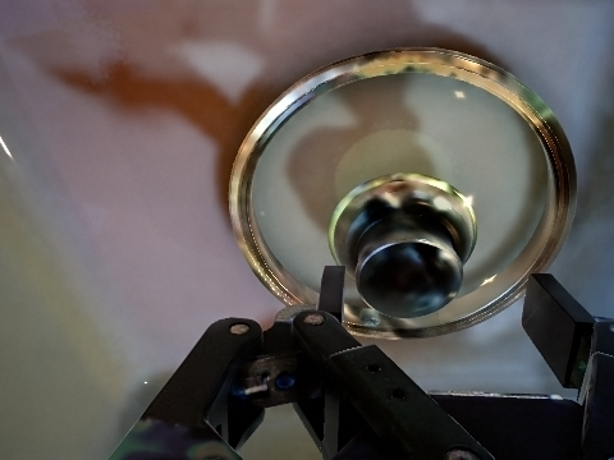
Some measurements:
Let me know the depth of the round disc at <491, 197>. Roughly is fine.
Close to 19 centimetres.
Estimate the distance from the camera to the surface at <288, 107>. Roughly is fine.
That's 18 centimetres.
what depth is the surface at <284, 291> at
Roughly is fine.
Its depth is about 24 centimetres.
Need depth of the surface at <426, 261> from the camera. Roughly is fine.
Roughly 17 centimetres.
Is the surface at <12, 35> nearer the camera than the surface at <21, 354>, or is it the reverse?
Looks like the surface at <12, 35>.
Along the viewing direction, how far away is the surface at <261, 291>? Roughly is fine.
It's about 27 centimetres away.
